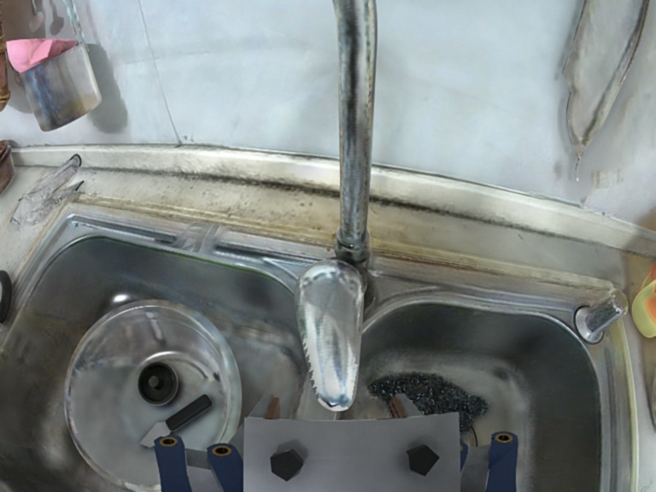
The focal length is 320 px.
Which is at a greater distance from the camera, the metal utensil holder near [62, 82] or the sink tap spout near [363, 32]? Return JSON.
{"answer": "metal utensil holder"}

What is the direct line distance between the metal utensil holder near [62, 82] and the tap lever near [325, 294] (cm)? Return JSON.
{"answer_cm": 37}

Looking at this photo, what's the depth of the tap lever near [325, 294] (cm)? Return JSON.
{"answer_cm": 22}

what depth is the long hanging strip near [591, 98] at
Answer in cm. Return JSON.
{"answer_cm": 21}

How far into the scene is the spot at pixel [331, 55], counting from the camera (cm)? Return JSON.
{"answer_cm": 27}

Does the spot at pixel [477, 256] lie farther from the camera than the spot at pixel [73, 184]? Return JSON.
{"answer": false}

